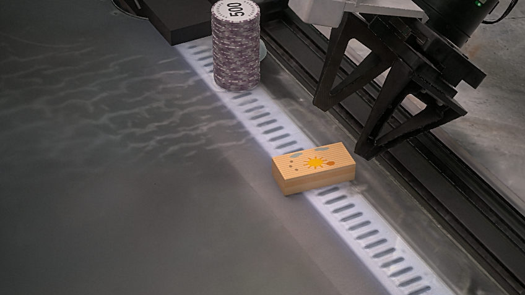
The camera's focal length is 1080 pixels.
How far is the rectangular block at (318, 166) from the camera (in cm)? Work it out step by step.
True size ≈ 6.2 cm
Edge pixels: (274, 177), (353, 159)
Size in the image = √((353 - 274)² + (177 - 159)²) = 81 px
Depth = focal length × true size / size in the image = 1080 × 6.2 / 81 = 82.7 cm
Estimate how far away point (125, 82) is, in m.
0.920
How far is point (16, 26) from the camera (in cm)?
98.1
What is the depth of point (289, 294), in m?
0.735
